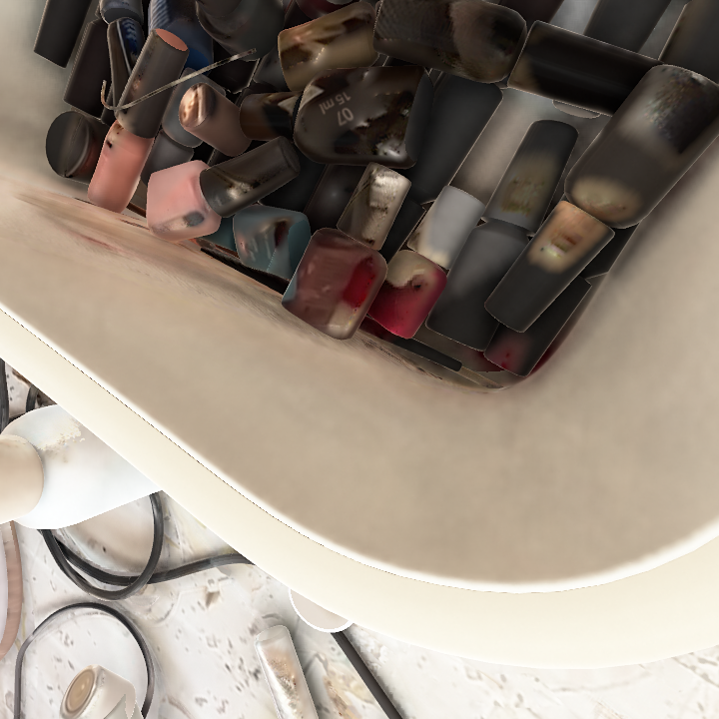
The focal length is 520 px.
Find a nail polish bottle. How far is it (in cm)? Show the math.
Pixel: (637, 156)
Opposite edges: (571, 169), (633, 225)
Size in the image = sqrt((633 - 571)^2 + (225 - 169)^2) = 84 px
Real size: about 2.3 cm
Distance from the camera = focal length * real size / size in the image = 520 * 2.3 / 84 = 14.2 cm
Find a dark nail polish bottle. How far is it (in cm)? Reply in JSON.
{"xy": [349, 101], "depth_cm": 17.1}
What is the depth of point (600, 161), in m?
0.138
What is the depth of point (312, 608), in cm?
20.5
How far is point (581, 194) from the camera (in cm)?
14.2
